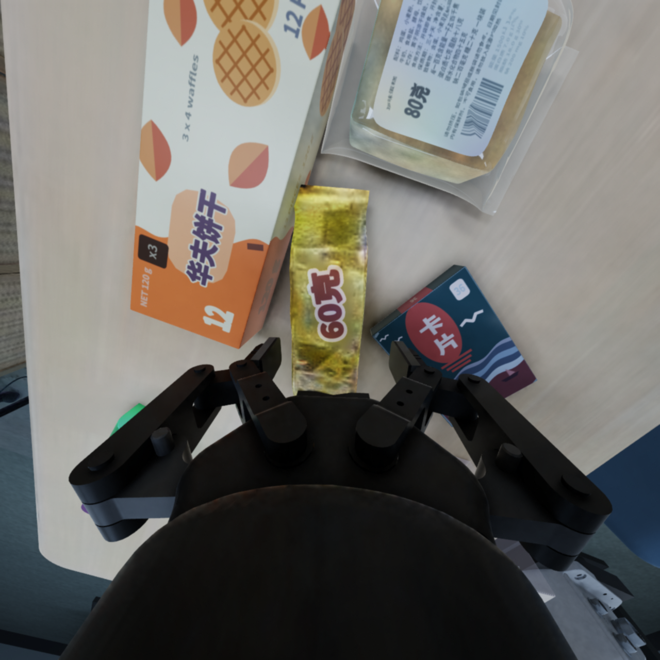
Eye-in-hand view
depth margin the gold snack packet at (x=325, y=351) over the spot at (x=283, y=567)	0.151 meters
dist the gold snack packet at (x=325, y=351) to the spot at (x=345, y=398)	0.088 meters
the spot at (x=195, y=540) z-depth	0.025 meters
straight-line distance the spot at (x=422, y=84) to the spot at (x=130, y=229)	0.245 meters
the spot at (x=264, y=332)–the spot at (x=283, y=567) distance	0.209 meters
